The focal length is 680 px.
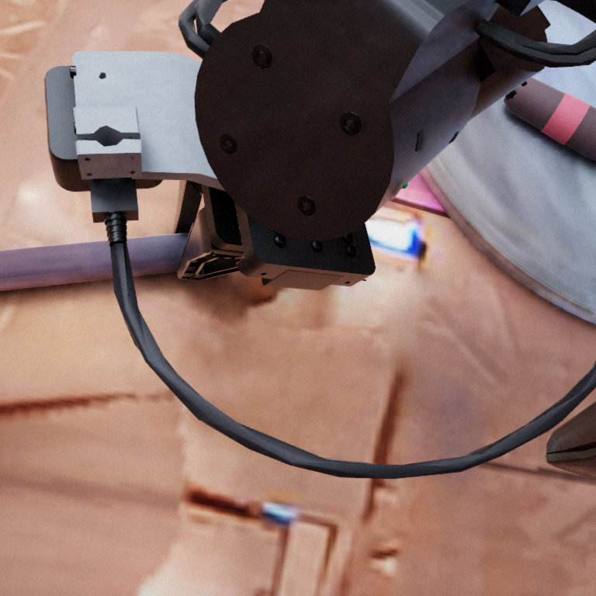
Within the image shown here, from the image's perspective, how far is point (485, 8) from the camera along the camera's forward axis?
0.542 ft

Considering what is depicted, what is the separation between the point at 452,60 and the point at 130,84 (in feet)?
0.416

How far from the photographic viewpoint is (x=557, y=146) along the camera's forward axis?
0.429 m

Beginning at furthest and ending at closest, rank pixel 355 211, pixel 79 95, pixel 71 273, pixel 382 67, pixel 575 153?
pixel 575 153, pixel 71 273, pixel 79 95, pixel 355 211, pixel 382 67

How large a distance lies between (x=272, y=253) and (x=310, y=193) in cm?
9.2

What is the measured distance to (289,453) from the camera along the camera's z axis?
0.704 ft

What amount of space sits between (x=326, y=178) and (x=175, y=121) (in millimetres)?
103

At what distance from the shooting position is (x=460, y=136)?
0.421 m

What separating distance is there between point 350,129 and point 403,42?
2.3 centimetres

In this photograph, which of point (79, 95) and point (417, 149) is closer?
point (417, 149)

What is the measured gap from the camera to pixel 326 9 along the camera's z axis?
14.2 centimetres

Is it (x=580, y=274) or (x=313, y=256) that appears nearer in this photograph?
(x=313, y=256)

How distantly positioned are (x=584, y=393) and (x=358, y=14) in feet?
0.487

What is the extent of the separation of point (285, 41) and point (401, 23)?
0.028 metres

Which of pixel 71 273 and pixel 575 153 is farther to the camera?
pixel 575 153

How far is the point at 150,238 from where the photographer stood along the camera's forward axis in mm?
345

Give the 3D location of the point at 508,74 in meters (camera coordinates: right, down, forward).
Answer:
(0.065, -0.069, 0.208)

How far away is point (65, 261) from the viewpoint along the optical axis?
332 mm

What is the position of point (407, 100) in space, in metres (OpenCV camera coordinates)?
(0.025, -0.045, 0.153)

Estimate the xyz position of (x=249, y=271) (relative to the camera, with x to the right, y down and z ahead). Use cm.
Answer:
(-1.9, -1.0, 26.1)

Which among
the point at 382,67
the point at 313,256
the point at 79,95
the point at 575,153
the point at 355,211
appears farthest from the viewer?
the point at 575,153

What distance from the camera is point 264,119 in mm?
165

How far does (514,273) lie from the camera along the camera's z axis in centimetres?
38.7
